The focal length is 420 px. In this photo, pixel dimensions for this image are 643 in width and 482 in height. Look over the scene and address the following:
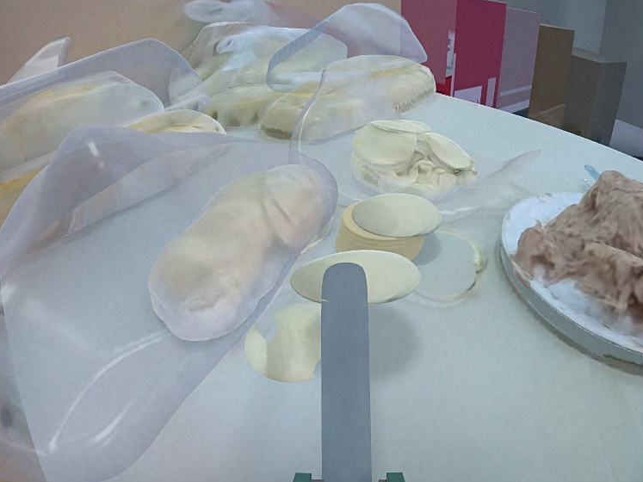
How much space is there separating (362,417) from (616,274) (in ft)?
0.70

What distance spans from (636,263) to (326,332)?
8.21 inches

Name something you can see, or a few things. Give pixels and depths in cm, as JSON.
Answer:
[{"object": "pink meat filling", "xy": [605, 250], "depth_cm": 24.4}, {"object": "grey filling spatula", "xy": [337, 369], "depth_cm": 14.9}, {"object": "clear bag", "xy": [73, 296], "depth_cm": 19.6}, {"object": "pale dough disc", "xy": [381, 271], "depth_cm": 22.7}]

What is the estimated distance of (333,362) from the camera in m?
0.15

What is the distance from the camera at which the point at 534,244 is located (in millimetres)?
274

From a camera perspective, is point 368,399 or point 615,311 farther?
point 615,311

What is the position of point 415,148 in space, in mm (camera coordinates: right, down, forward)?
(93, -94, 405)

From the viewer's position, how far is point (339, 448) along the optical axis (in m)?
0.11

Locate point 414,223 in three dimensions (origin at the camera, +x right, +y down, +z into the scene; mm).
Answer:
(71, -14, 313)

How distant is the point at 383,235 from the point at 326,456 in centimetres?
20.6

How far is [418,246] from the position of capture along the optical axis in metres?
0.32

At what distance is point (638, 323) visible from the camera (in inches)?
8.30

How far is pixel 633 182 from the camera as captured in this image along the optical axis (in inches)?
10.26

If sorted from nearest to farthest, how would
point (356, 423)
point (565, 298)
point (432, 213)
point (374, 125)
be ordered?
point (356, 423) < point (565, 298) < point (432, 213) < point (374, 125)

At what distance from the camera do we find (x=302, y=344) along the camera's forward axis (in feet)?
0.82

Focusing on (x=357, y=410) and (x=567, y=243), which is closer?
(x=357, y=410)

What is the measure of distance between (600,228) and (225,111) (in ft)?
1.70

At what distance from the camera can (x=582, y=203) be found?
0.30m
